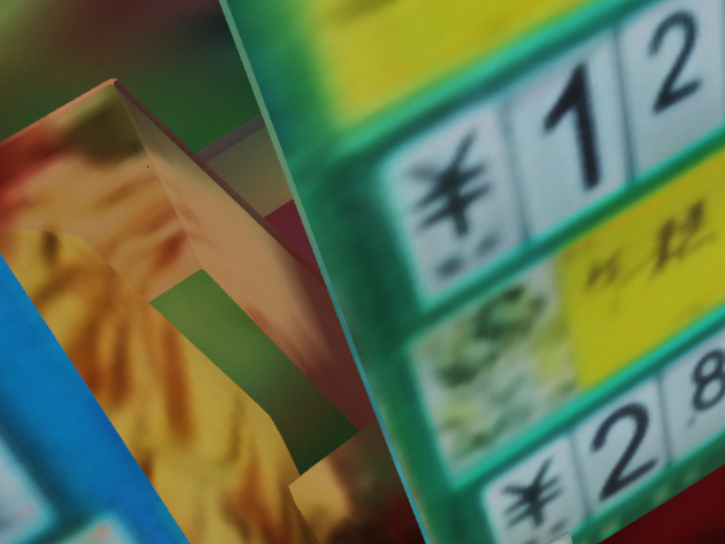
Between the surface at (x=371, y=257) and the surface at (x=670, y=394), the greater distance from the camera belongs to the surface at (x=670, y=394).
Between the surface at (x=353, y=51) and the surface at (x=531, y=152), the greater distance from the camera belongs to the surface at (x=531, y=152).
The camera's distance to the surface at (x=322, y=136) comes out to 32.1 centimetres.
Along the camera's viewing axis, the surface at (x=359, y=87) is 31.8 centimetres out.
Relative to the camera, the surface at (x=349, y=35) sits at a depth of 30.8 centimetres.
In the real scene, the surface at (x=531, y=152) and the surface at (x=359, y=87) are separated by 6.1 centimetres, point to point.
